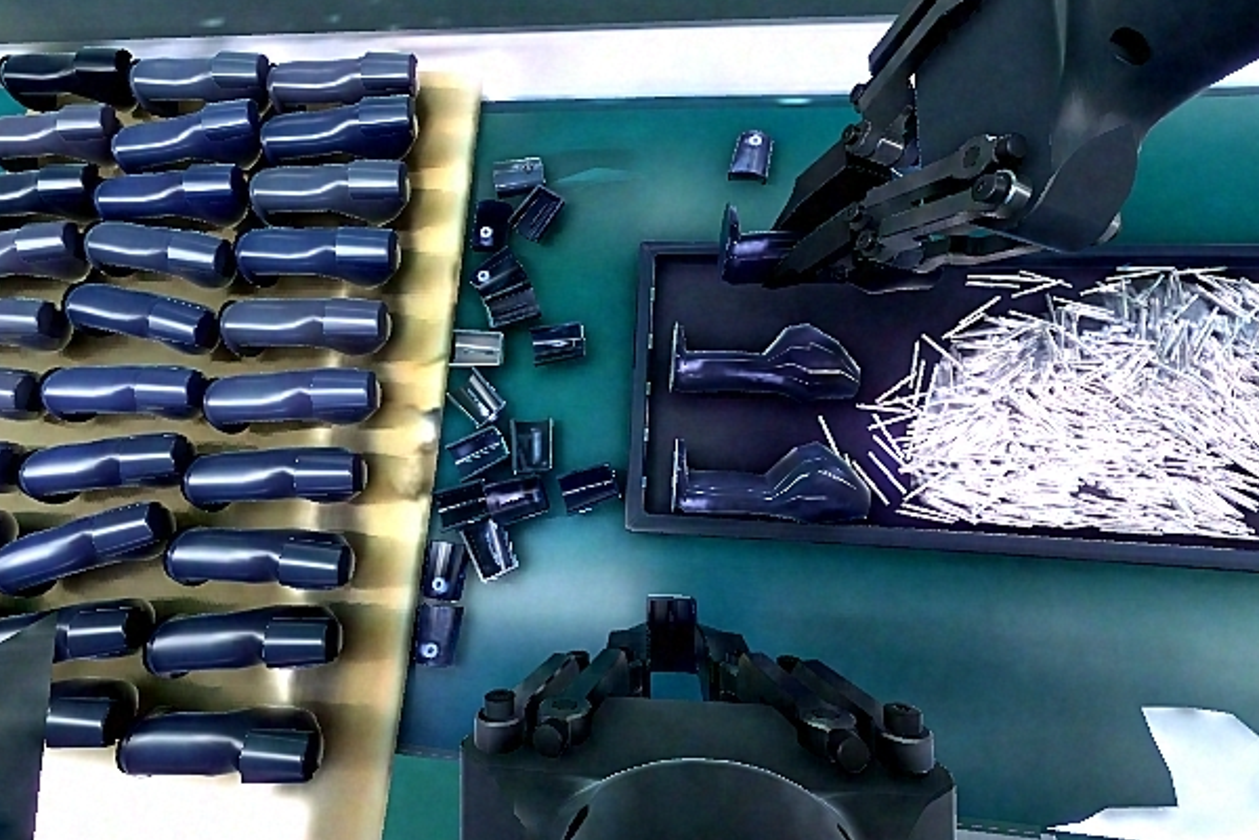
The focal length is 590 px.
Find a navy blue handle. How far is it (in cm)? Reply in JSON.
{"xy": [212, 643], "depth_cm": 26.7}
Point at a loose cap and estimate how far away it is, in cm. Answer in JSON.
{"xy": [477, 397], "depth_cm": 31.9}
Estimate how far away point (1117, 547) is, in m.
0.258
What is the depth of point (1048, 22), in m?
0.140
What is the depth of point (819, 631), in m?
0.275
